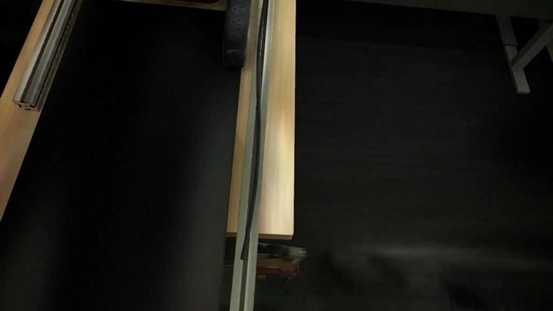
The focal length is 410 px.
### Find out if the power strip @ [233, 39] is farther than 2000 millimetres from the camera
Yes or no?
no

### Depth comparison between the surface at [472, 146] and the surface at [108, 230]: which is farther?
The surface at [472, 146] is the farther one.

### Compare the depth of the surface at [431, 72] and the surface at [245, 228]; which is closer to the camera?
The surface at [245, 228] is in front.

